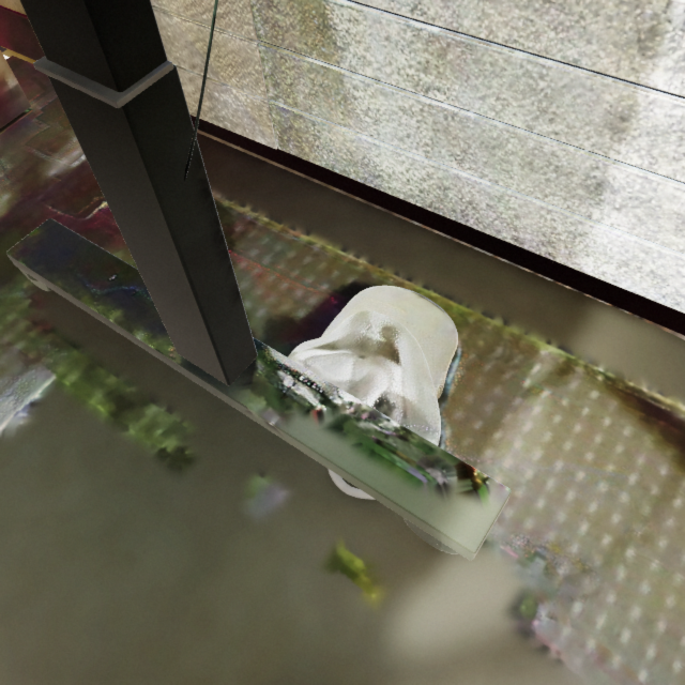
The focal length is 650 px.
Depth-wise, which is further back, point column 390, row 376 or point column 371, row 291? point column 371, row 291
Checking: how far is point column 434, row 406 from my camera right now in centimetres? 77.1 cm
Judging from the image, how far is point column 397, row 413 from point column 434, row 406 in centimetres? 4.7 cm
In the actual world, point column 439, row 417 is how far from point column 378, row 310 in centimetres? 16.7 cm
